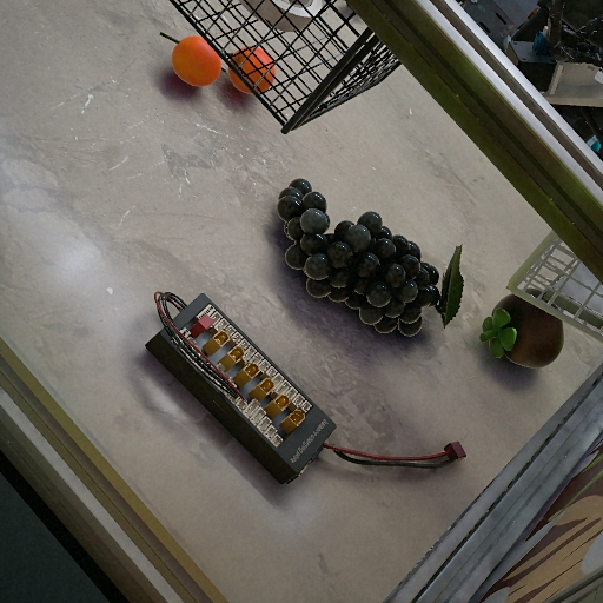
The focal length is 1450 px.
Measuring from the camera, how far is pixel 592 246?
0.652m

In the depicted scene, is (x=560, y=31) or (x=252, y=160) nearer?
(x=560, y=31)

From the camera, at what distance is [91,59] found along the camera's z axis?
3.716 ft

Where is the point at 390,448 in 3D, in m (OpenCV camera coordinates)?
(0.066, 0.109, 1.079)

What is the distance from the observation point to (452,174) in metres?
1.339

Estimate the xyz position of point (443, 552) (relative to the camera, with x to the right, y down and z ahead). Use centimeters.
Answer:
(10.4, 18.5, 106.7)

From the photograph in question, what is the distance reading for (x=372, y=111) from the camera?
1322mm

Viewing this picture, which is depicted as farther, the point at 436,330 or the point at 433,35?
the point at 436,330

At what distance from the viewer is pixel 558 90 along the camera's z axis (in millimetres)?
1093

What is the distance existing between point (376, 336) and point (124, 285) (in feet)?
0.744

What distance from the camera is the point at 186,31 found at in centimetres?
122.6

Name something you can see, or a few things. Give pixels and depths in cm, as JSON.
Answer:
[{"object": "white wire basket", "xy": [547, 245], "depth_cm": 70.0}, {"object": "black fake grapes", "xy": [384, 259], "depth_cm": 111.9}, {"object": "black wire basket", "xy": [336, 75], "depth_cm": 71.9}, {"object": "black power board", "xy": [223, 385], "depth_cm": 98.0}]

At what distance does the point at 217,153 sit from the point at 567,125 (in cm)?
53.1

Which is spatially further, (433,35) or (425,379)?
(425,379)

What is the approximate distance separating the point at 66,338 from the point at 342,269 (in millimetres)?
245

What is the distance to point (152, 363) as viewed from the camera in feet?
3.243

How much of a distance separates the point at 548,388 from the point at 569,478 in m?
0.091

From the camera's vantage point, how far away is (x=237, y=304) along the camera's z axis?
1.071 meters
